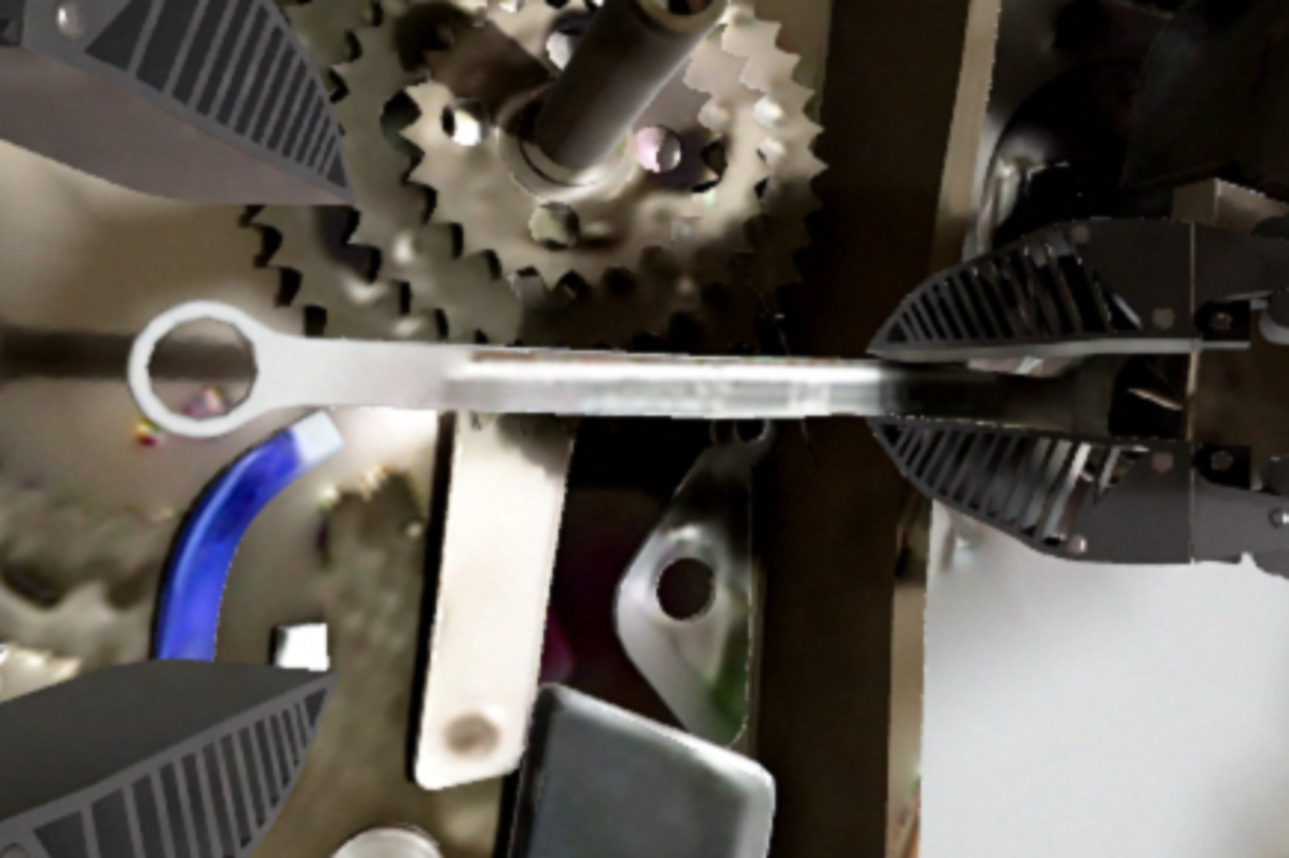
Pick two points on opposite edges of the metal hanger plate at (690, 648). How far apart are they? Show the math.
Physical span: about 4.2 cm
Edge pixels: (627, 566), (751, 582)
Span in pixels = sqrt((751 - 627)^2 + (582 - 566)^2) = 125 px
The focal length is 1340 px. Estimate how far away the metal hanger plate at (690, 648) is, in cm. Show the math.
Depth = focal length * physical span / span in pixels = 1340 * 4.2 / 125 = 45.0 cm
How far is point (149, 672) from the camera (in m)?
0.162
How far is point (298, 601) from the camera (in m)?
0.378
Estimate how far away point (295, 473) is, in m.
0.372
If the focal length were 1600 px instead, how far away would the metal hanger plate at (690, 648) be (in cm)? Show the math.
Depth = focal length * physical span / span in pixels = 1600 * 4.2 / 125 = 53.8 cm
